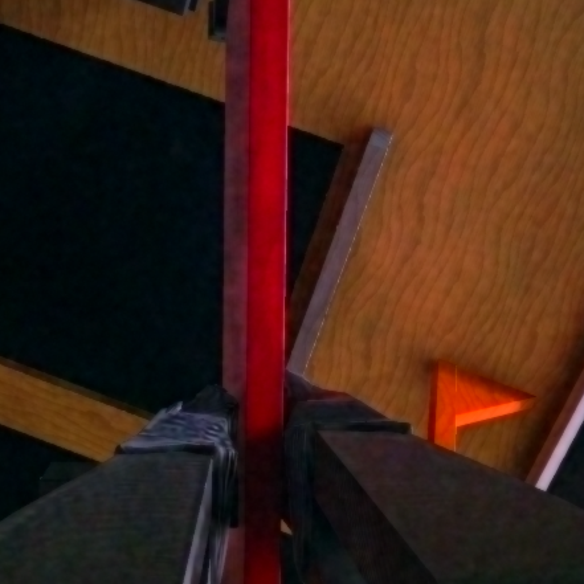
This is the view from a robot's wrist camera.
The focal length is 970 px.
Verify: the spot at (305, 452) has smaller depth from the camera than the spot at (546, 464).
yep
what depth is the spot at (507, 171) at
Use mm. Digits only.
373
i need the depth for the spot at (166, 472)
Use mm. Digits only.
107
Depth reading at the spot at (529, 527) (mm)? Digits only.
86
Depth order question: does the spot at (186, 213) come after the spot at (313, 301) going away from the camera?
yep
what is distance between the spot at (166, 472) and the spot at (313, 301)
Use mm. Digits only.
266
